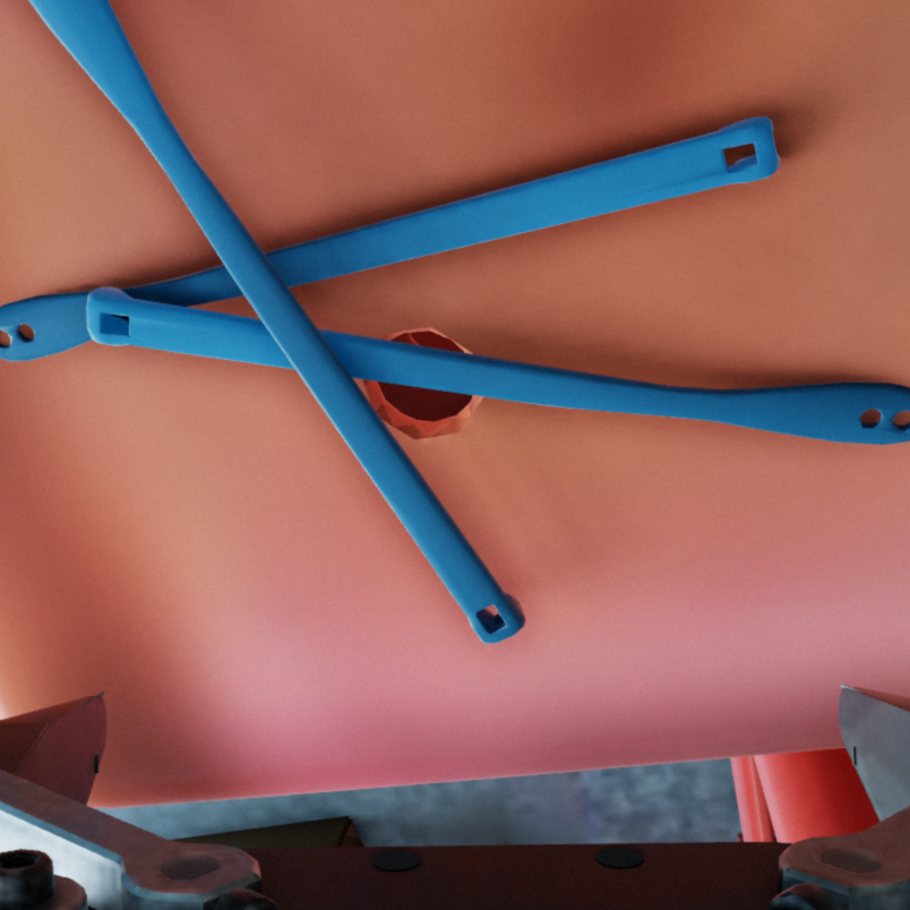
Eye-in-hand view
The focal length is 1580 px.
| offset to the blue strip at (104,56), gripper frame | left 5 cm; up 9 cm; forward 2 cm |
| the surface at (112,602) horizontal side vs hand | left |
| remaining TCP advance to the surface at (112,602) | 7 cm |
